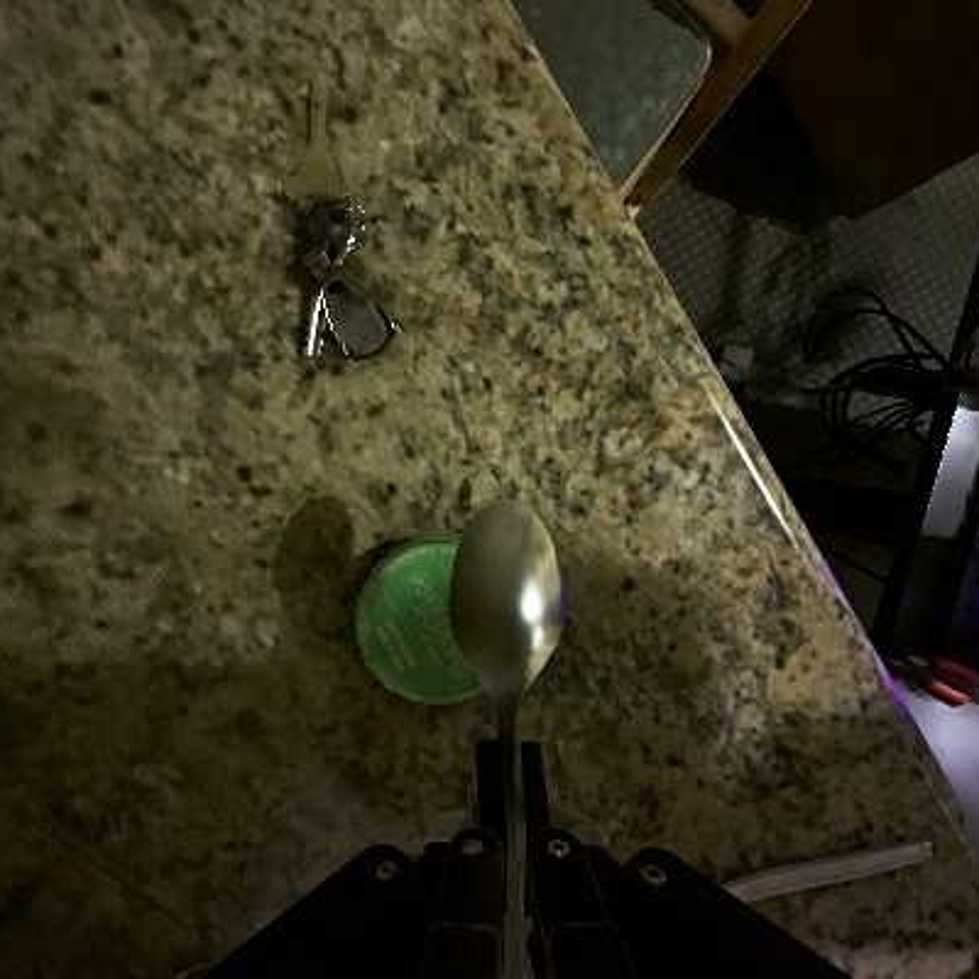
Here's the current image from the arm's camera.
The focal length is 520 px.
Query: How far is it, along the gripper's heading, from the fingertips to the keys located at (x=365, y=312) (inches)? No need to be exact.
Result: The along-axis distance from the fingertips to the keys located at (x=365, y=312) works out to 3 inches.
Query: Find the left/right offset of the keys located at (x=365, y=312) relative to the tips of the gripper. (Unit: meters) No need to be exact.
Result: Centering the tool tip on the keys located at (x=365, y=312) calls for a sideways translation of 0.05 meters to the left.
